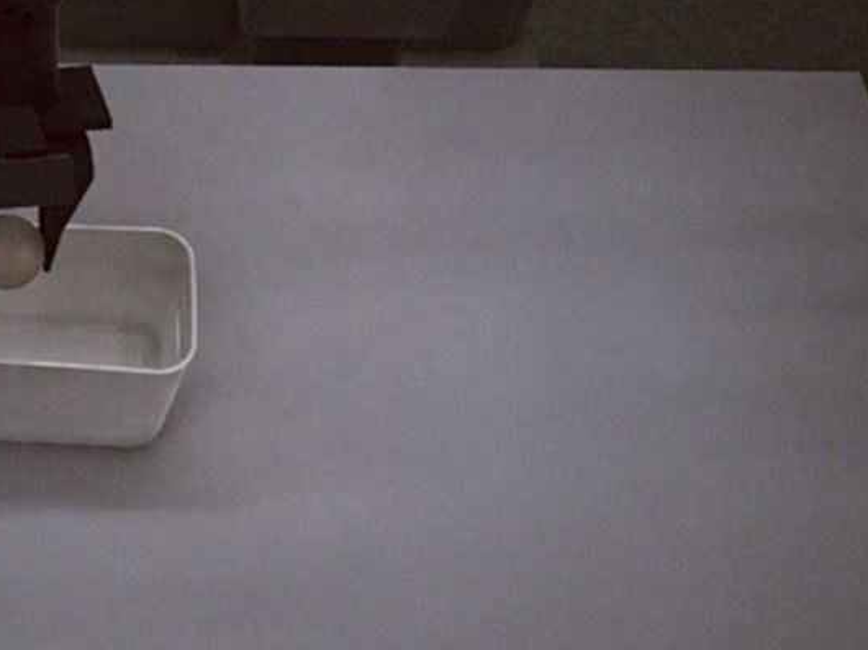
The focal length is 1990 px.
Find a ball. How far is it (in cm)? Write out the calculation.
Pixel: (9, 251)
Endpoints: (7, 214), (7, 289)
Size in pixels = 289 − 214 = 75 px
Actual size ≈ 3.9 cm
Distance from the camera = focal length × actual size / size in pixels = 1990 × 3.9 / 75 = 103.5 cm
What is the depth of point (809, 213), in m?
1.33
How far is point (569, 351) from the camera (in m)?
1.24
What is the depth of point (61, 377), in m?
1.07
